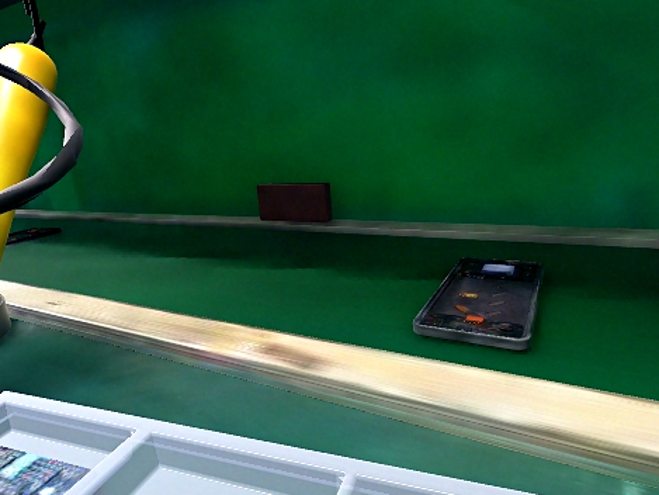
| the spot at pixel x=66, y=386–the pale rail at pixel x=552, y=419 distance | 28.2 centimeters. |
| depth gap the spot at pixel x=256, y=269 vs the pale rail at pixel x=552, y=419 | 30.7 centimeters. |
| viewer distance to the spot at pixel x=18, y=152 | 27.6 centimeters. |
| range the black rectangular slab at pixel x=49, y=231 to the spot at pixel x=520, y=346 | 85.3 centimeters. |
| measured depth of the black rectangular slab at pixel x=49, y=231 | 82.3 centimeters. |
